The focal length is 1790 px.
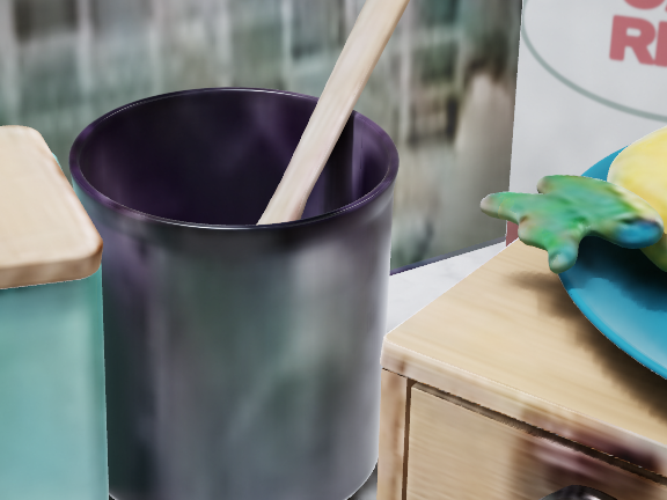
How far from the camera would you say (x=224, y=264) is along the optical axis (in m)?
0.68

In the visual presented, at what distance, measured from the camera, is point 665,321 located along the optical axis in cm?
62.5

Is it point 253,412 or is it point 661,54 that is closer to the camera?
point 253,412

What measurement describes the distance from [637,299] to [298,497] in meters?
0.18

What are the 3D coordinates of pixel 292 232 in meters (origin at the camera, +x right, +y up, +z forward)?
(-0.016, 0.007, 0.677)

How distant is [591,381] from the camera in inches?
23.42

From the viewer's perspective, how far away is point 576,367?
1.976ft

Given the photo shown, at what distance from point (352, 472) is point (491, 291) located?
0.461 ft

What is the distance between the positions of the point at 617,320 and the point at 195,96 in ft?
0.85

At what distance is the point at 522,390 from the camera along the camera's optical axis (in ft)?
1.93

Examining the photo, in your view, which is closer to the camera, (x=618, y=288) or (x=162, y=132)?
(x=618, y=288)

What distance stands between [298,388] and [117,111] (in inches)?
5.83

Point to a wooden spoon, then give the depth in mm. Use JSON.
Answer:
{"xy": [338, 105], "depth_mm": 766}

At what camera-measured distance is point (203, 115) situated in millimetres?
792

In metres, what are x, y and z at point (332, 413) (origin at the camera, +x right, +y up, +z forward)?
(0.000, -0.067, 0.728)

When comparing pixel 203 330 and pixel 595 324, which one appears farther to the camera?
pixel 203 330

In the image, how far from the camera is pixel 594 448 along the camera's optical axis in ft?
1.89

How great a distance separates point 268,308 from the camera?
27.20 inches
